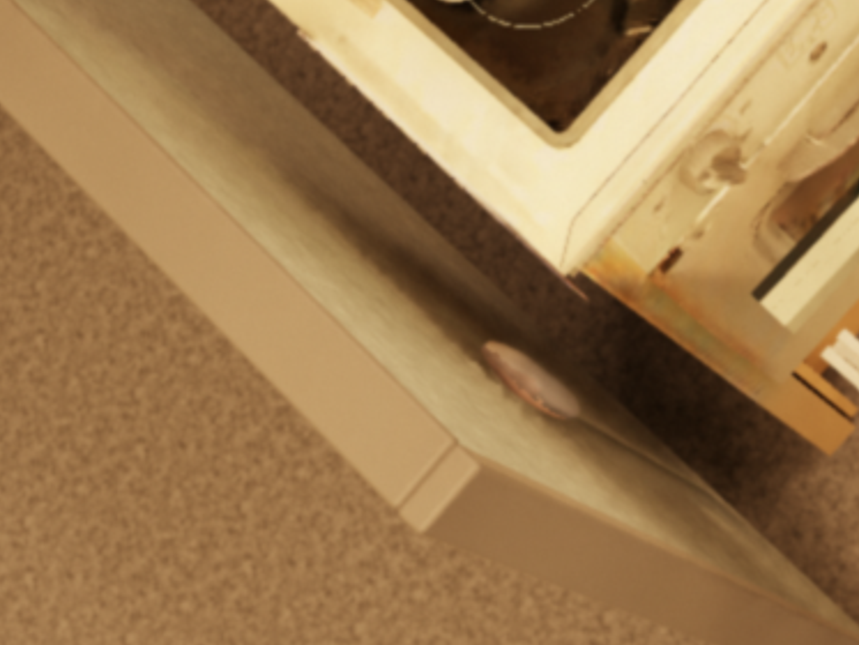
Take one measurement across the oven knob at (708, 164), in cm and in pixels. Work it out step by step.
True size ~ 3.9 cm
Edges: (679, 176), (741, 152)
Size in pixels = sqrt((741 - 679)**2 + (176 - 152)**2) = 66 px
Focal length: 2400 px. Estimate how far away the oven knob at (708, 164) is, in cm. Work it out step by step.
Depth = focal length * true size / size in pixels = 2400 * 3.9 / 66 = 141.8 cm
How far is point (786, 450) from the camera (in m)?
1.946
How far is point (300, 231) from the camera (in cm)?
135.9
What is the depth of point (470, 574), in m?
2.034
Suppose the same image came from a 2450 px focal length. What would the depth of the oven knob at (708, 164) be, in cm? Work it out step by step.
Depth = focal length * true size / size in pixels = 2450 * 3.9 / 66 = 144.8 cm
